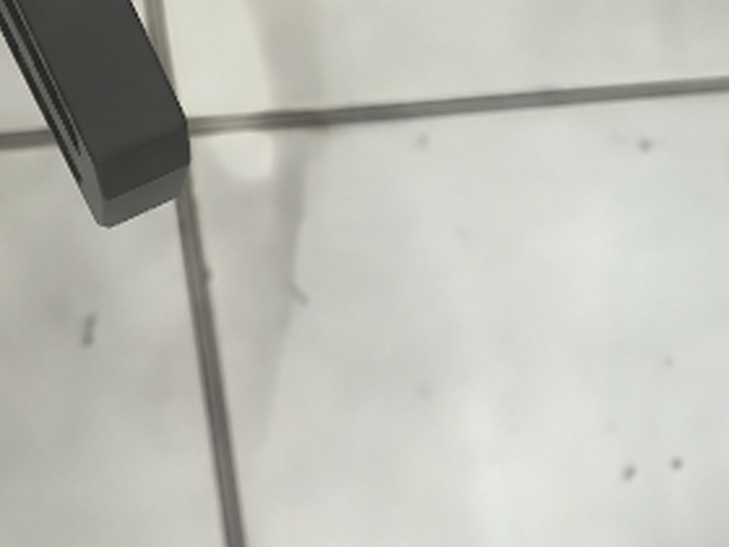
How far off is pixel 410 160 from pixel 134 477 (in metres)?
0.103

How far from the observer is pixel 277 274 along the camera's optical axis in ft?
1.097

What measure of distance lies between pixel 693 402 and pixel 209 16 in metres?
0.153

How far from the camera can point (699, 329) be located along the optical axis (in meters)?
0.362

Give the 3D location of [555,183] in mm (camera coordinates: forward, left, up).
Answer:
(358, -48, 23)

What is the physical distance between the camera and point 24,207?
1.052ft

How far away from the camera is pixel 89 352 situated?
12.55 inches

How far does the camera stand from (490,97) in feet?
1.174

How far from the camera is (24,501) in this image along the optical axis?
1.014ft

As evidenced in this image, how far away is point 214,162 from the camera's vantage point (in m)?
0.335

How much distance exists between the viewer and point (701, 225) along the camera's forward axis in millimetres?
368

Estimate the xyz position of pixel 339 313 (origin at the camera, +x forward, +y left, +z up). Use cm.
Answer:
(33.7, 0.6, -1.0)

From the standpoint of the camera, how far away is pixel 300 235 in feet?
1.108

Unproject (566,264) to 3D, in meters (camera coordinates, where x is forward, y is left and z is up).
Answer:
(0.355, -0.050, 0.002)
